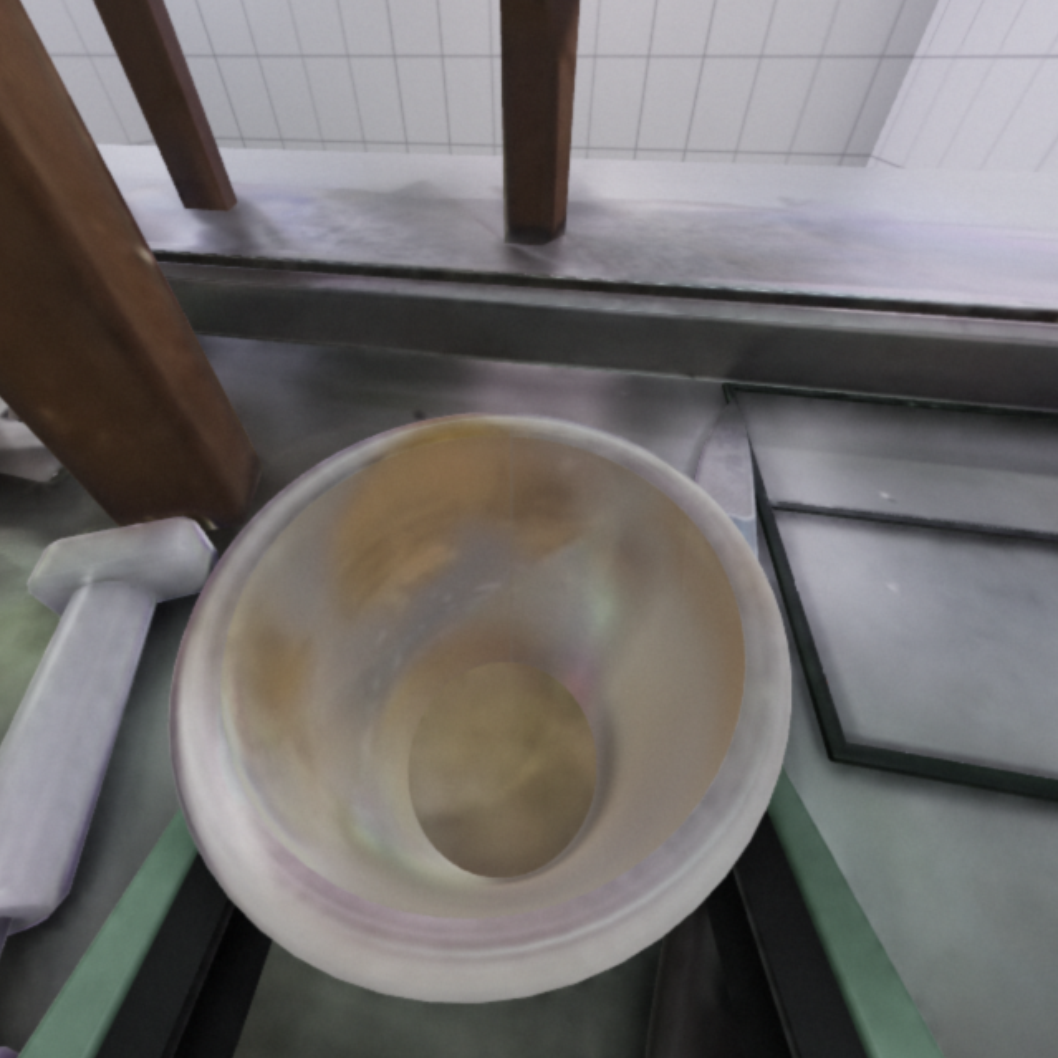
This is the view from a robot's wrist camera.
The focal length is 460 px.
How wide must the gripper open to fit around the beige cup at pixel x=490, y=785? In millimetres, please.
70 millimetres

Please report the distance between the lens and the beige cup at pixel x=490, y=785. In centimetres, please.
11.5 centimetres

